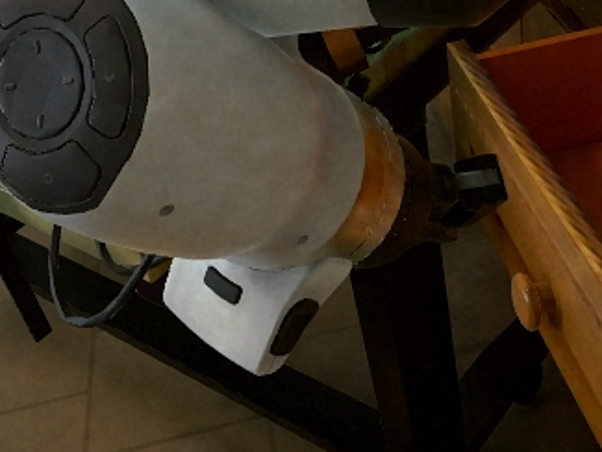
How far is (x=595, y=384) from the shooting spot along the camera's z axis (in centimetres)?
56.5

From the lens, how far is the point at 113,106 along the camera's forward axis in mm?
249

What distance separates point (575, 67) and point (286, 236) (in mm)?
545

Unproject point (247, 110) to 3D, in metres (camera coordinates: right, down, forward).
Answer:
(-0.017, -0.036, 0.278)

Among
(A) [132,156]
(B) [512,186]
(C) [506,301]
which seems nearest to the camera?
(A) [132,156]

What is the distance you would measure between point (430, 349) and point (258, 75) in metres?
0.784

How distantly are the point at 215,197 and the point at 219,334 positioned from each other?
0.134 metres

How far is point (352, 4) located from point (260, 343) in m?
0.161

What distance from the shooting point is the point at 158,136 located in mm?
253

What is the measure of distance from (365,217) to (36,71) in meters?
0.153

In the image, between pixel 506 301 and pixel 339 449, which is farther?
pixel 506 301

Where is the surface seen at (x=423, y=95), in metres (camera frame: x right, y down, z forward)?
(0.118, -0.127, 0.850)

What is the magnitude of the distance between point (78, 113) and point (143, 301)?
1323 mm

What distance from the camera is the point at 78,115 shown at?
254mm

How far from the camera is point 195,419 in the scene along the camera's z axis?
152.6 centimetres

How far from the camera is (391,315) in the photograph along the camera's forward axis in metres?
0.937

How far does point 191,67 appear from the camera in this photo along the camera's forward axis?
25.8 centimetres

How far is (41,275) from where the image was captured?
1.660 metres

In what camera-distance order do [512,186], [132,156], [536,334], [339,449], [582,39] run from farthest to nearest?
[536,334] → [339,449] → [582,39] → [512,186] → [132,156]

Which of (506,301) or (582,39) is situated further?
(506,301)

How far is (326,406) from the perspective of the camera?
4.249 ft

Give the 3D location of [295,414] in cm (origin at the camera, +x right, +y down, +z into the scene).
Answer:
(-0.7, 27.1, 129.6)

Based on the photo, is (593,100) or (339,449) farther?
(339,449)
